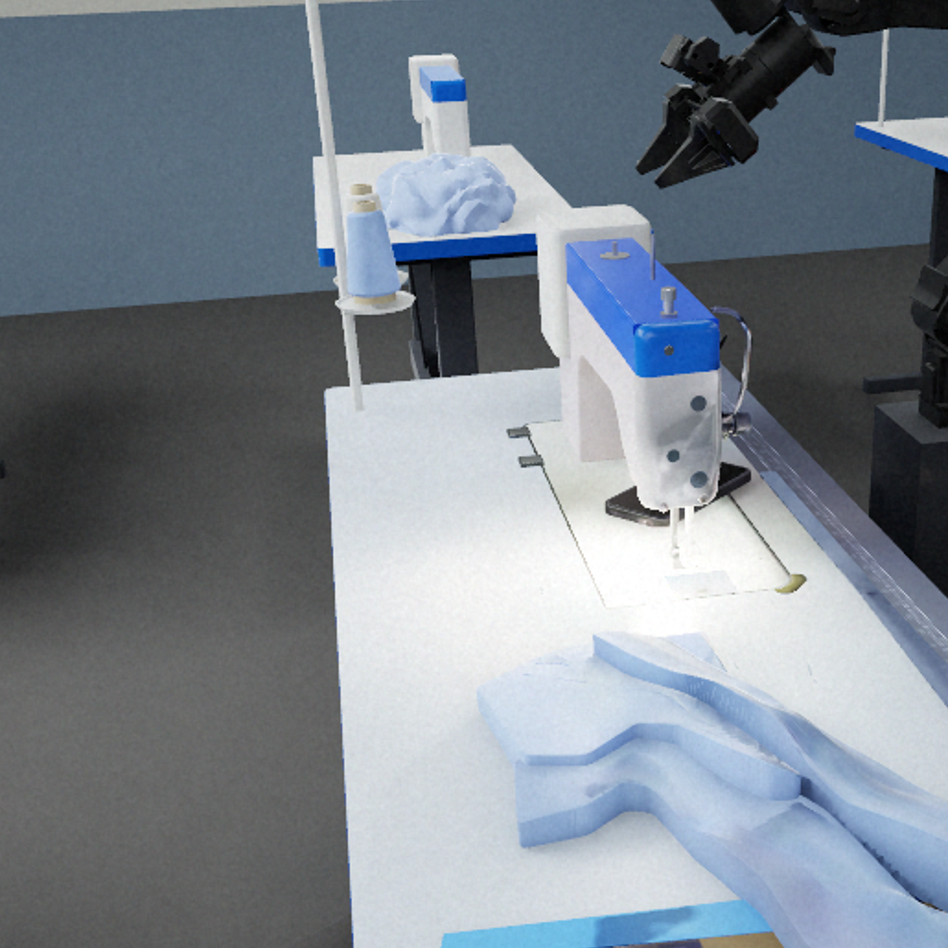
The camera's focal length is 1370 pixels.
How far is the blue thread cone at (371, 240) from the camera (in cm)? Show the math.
True size: about 11.2 cm
Endpoints: (369, 200), (375, 303)
Size in pixels = sqrt((375 - 369)^2 + (303 - 200)^2) = 103 px
Distance = focal length * true size / size in pixels = 1370 * 11.2 / 103 = 149.0 cm
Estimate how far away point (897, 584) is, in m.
1.202
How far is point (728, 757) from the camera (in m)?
0.889
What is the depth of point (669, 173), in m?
1.356
